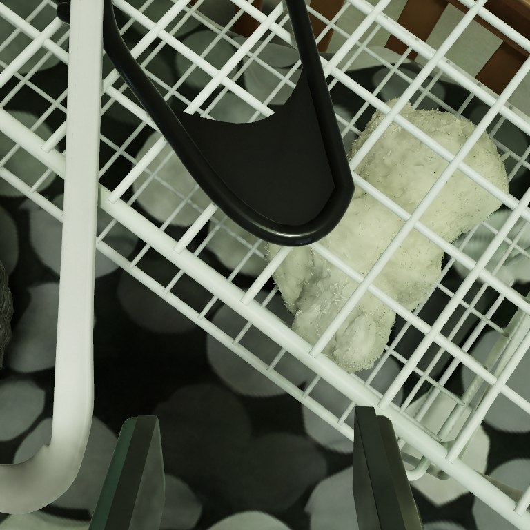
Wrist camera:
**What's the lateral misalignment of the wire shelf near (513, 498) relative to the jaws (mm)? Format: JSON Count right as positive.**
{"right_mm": 106}

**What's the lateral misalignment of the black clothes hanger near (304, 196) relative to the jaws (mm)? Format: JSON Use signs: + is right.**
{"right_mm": 14}

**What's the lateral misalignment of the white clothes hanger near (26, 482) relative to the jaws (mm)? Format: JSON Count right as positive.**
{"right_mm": -64}

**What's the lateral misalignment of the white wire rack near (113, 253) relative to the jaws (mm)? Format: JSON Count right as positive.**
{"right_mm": -94}

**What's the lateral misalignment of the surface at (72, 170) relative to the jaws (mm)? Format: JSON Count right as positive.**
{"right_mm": -57}

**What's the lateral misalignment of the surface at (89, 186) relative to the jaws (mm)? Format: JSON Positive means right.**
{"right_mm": -52}

